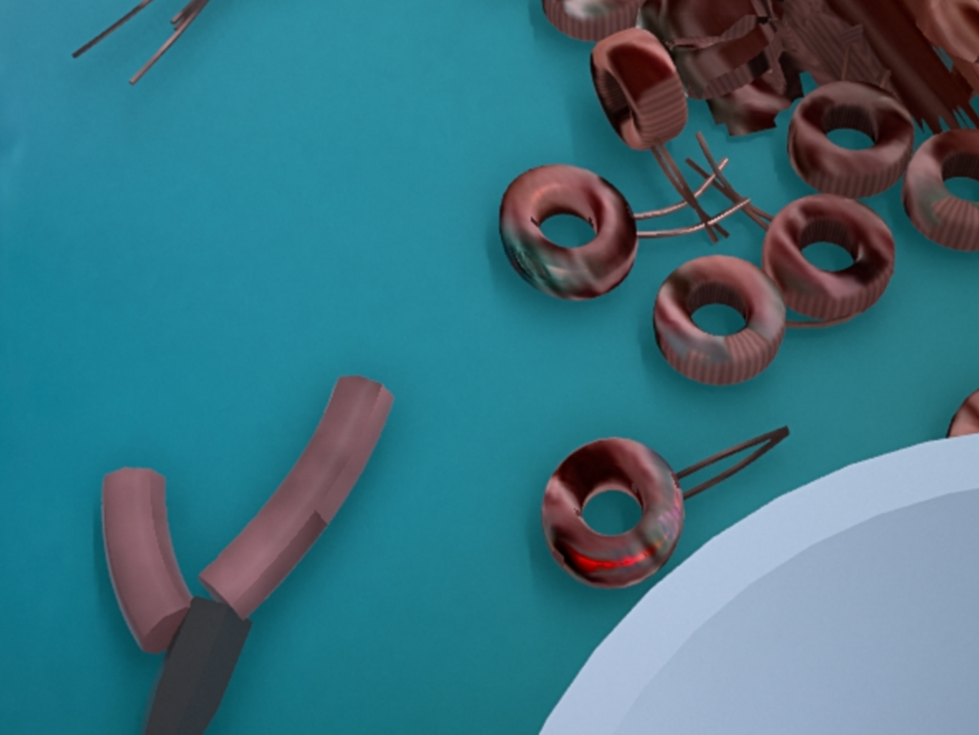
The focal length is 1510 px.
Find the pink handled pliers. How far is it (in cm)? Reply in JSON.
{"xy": [205, 626], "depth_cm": 28.2}
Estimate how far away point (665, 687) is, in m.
0.155
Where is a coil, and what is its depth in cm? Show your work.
Pixel: (821, 216)
Endpoints: (762, 265), (894, 246)
Size in pixels = √((894 − 762)² + (265 − 246)²) = 133 px
True size ≈ 2.7 cm
Depth = focal length × true size / size in pixels = 1510 × 2.7 / 133 = 30.7 cm
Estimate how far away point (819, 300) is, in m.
0.310
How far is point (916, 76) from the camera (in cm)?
33.7
